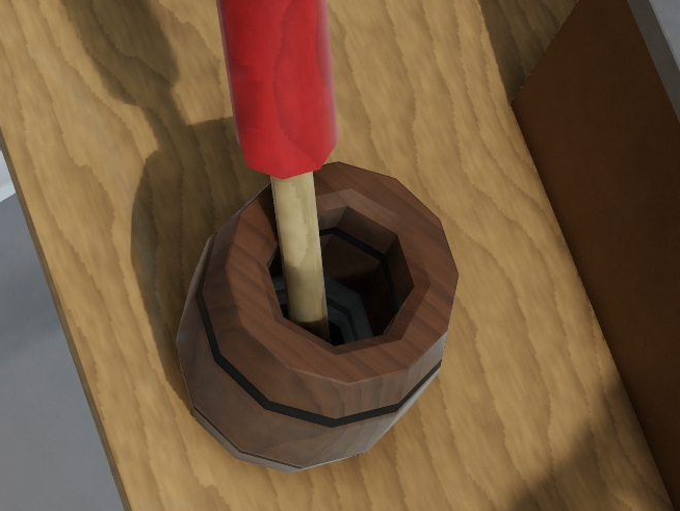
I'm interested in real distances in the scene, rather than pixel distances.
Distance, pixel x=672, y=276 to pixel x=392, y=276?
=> 5.1 cm
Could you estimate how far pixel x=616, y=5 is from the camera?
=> 34.5 cm
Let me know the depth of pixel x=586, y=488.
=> 37.2 cm
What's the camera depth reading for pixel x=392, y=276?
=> 33.3 cm
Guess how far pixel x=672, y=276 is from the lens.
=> 35.0 cm
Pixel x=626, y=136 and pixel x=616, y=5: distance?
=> 2.3 cm
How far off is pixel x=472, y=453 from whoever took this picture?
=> 37.0 cm
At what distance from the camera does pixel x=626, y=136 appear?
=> 35.3 cm
